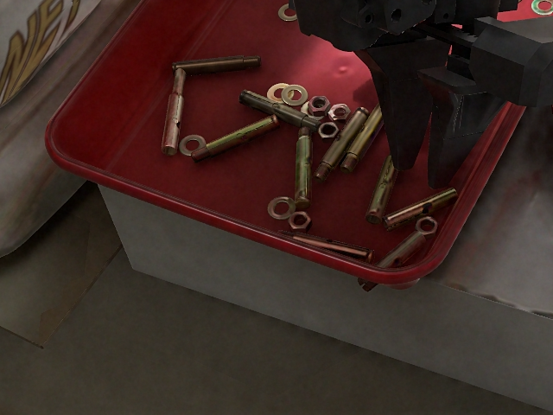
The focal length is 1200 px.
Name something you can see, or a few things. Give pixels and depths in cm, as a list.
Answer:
- nut (435,226): 64.4 cm
- sleeve (409,217): 64.8 cm
- metal anchor bolt (221,62): 73.6 cm

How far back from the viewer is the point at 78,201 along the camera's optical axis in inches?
32.67

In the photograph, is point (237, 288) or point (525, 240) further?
point (237, 288)

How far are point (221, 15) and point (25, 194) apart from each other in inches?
6.70

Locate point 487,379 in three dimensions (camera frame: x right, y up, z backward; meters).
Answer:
(0.122, -0.099, -0.692)

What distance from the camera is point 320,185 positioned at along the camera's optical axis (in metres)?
0.679

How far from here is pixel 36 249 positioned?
80.9 centimetres

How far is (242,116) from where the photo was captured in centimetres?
71.9

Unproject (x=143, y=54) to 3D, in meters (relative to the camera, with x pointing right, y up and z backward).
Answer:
(-0.081, 0.093, -0.726)

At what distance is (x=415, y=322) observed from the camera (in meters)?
0.678

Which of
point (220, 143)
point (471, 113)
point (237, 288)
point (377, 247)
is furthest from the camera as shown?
point (237, 288)

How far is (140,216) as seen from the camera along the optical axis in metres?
0.726

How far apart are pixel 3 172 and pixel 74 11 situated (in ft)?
0.354

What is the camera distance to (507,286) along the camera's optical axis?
626mm

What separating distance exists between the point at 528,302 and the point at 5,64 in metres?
0.305

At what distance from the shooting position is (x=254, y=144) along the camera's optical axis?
27.72 inches

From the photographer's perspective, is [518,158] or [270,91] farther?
[270,91]

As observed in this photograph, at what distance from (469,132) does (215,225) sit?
139mm
